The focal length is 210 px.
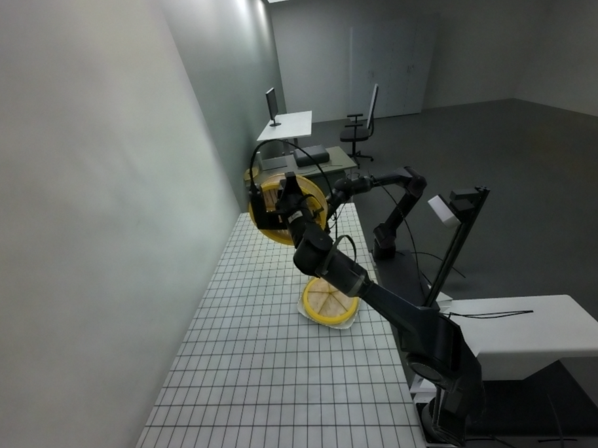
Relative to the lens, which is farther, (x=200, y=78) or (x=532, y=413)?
(x=200, y=78)

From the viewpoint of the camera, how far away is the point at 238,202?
2.234 m

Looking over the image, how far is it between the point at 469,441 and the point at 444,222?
125.9 cm

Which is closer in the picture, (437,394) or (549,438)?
(437,394)

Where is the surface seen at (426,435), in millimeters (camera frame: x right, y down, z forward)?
(328, 546, 514)

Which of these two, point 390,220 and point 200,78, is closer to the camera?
point 390,220

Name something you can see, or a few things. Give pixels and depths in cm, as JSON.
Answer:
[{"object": "white square plate", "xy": [342, 326], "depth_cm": 75.8}]

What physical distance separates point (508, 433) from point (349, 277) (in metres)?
1.244

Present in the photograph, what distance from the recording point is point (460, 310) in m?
0.826

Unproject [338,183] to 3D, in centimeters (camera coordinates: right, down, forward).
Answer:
(14.3, -14.3, 74.1)

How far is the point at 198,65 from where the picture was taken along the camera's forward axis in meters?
1.698

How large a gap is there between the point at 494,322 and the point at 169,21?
240.2cm

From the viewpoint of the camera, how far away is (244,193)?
2416 mm

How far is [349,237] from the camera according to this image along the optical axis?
0.325m

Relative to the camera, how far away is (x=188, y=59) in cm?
156.7

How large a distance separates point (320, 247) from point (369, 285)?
0.341 ft

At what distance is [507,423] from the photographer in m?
0.839

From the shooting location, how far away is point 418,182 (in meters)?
0.704
